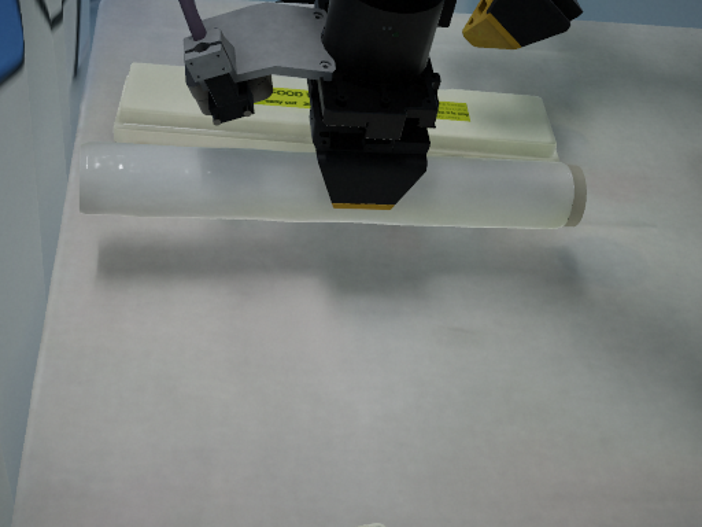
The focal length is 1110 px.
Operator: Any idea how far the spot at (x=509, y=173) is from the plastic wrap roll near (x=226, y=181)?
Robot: 17.1 centimetres
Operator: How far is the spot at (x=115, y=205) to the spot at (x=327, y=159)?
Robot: 13.0 centimetres
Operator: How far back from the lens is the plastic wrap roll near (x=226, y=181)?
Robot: 63.5 centimetres
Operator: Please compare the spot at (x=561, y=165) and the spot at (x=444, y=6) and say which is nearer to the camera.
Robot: the spot at (x=444, y=6)
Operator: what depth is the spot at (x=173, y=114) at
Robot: 80.2 centimetres
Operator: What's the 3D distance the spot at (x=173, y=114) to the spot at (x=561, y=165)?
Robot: 28.6 centimetres
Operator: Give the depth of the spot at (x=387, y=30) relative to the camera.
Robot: 54.7 centimetres
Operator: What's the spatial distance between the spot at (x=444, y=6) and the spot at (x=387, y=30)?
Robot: 4.1 centimetres
